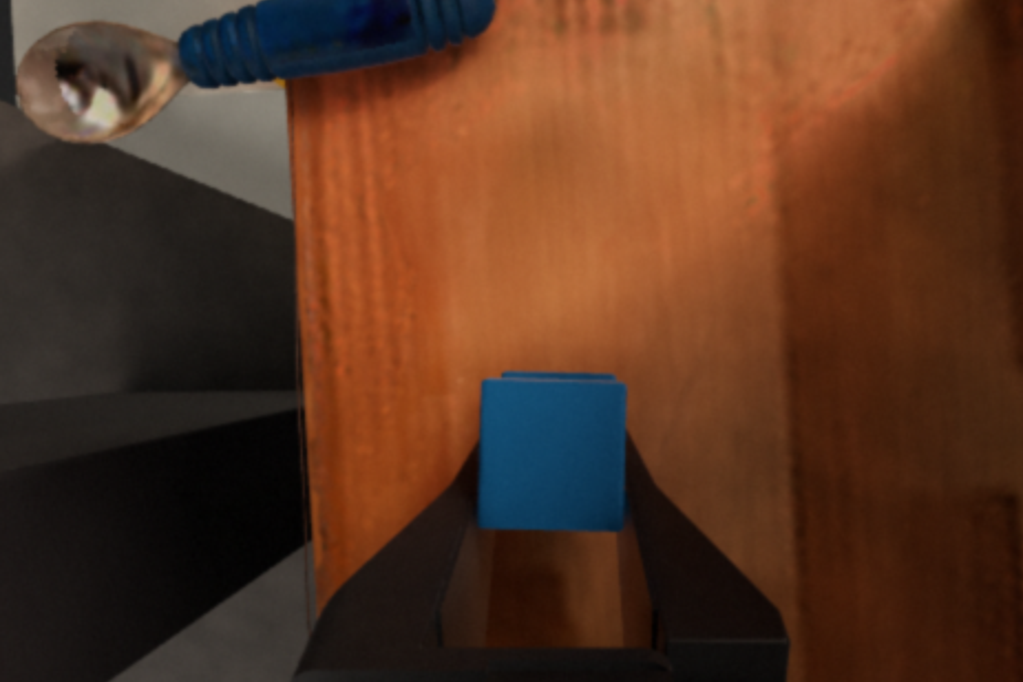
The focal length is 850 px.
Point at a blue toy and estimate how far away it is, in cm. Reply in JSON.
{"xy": [522, 435], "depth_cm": 17.5}
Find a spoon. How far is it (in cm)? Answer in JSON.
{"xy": [76, 71], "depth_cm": 24.0}
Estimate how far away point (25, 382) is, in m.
0.985
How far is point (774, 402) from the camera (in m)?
0.233
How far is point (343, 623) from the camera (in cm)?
14.3
